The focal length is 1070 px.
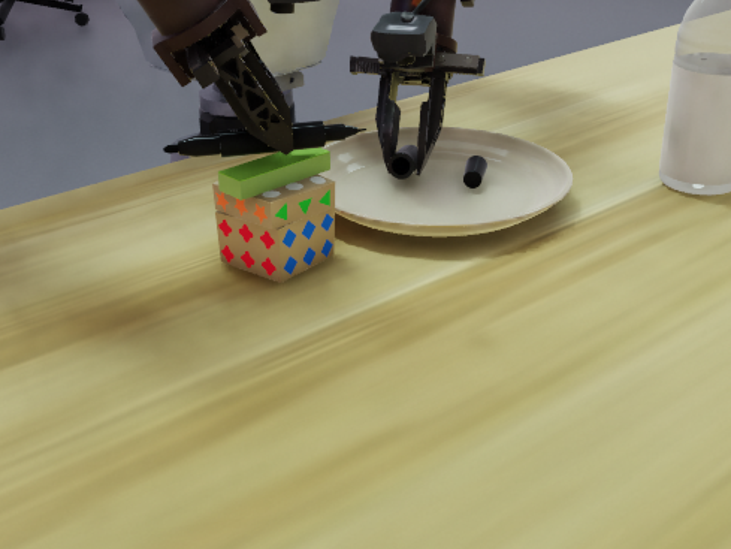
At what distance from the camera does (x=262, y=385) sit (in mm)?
559

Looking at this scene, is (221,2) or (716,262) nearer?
(221,2)

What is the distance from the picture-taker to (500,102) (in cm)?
99.2

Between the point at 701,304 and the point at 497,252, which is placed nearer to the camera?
the point at 701,304

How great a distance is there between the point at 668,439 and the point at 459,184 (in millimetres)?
328

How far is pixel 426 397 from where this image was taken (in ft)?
1.799

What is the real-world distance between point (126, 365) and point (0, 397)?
0.066 m

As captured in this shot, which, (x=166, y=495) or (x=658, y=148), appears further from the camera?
(x=658, y=148)

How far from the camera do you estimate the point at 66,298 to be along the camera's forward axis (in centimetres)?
64.7

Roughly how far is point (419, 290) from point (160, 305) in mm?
156

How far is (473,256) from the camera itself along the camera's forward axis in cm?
69.8

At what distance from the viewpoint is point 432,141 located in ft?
2.601

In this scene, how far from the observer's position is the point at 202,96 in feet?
3.162

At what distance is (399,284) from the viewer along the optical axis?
662 mm

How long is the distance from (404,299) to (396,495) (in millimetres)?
187

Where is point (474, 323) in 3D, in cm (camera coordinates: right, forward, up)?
(6.3, 61.7, -2.8)

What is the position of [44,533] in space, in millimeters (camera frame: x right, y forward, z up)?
(-137, 454, -110)
